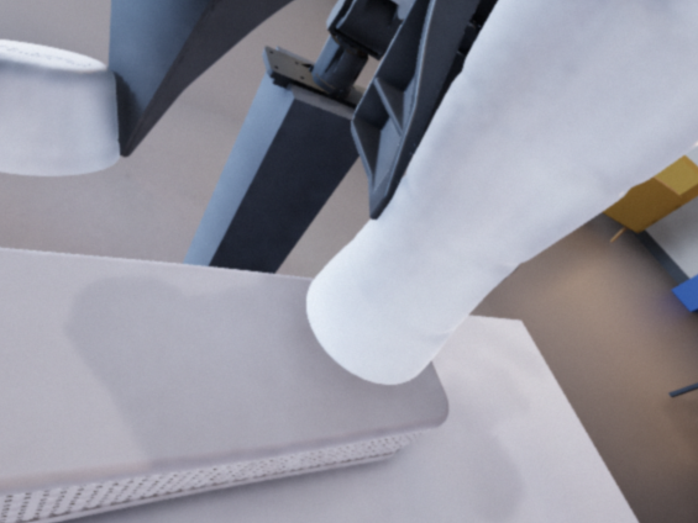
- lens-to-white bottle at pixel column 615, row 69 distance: 9.1 centimetres.
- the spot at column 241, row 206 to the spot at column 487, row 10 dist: 50.4 centimetres.
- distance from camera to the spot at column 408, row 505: 24.6 centimetres.
